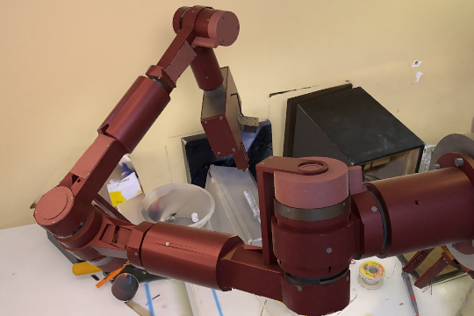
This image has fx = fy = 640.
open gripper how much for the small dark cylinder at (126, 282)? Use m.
0.05m.
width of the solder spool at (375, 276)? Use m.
0.05m.
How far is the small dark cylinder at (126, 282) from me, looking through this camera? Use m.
1.22m.
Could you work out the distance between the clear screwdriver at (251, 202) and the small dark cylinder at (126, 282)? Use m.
0.29m.
